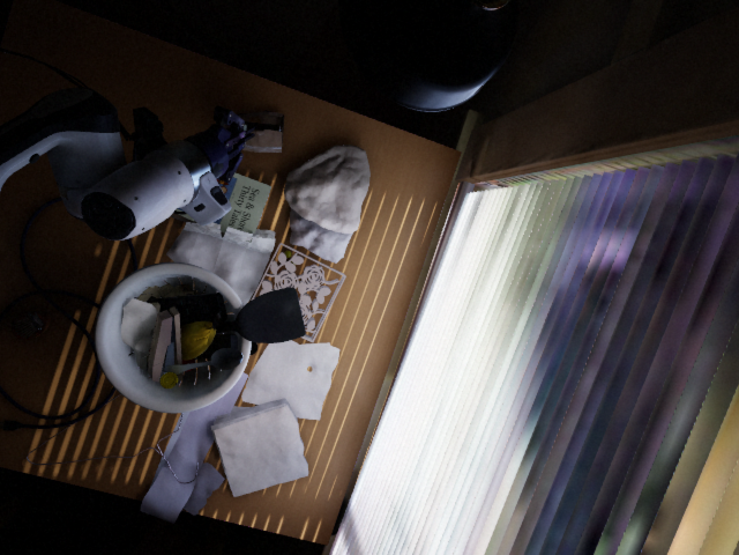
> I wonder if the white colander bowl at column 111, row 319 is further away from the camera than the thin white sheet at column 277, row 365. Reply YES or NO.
NO
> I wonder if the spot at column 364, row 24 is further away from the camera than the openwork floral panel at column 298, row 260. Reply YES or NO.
NO
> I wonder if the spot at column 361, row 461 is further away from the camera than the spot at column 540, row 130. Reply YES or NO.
YES
